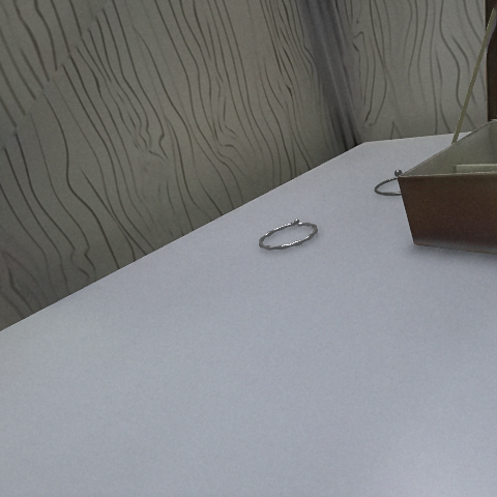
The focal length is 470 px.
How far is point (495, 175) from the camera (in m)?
0.329
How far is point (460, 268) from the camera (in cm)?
34.7
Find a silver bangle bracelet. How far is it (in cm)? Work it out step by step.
Pixel: (300, 241)
Edges: (262, 247), (314, 224)
Apparent size = sqrt((314 - 262)**2 + (247 - 224)**2) = 57 px
Actual size ~ 6.3 cm
Distance from the camera = focal length * actual size / apparent size = 470 * 6.3 / 57 = 51.9 cm
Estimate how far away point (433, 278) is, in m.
0.345
